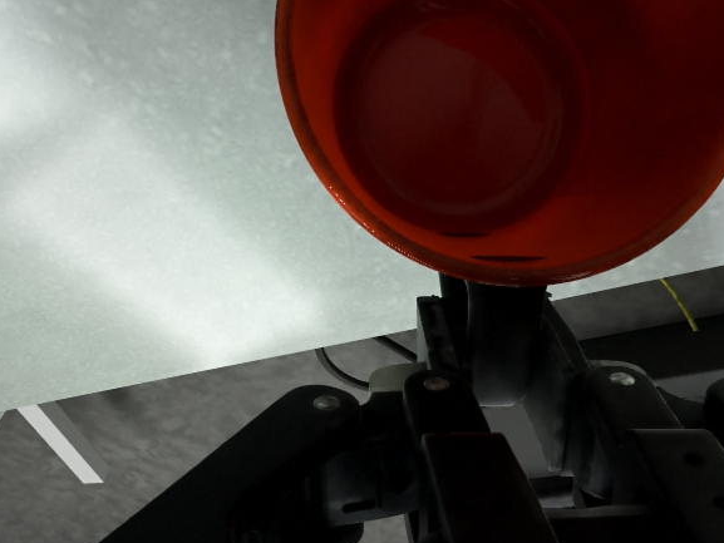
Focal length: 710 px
Point (564, 103) lies at roughly 0.20 m from the camera.
Weighing point (331, 304) against point (227, 411) for camera distance, the nearer is point (331, 304).
Between point (444, 322) and point (265, 33), the distance is 0.14 m.
Seen from the camera, point (198, 427) lies at a depth of 1.73 m.
From where the picture was taken, point (290, 385) is about 1.59 m away.
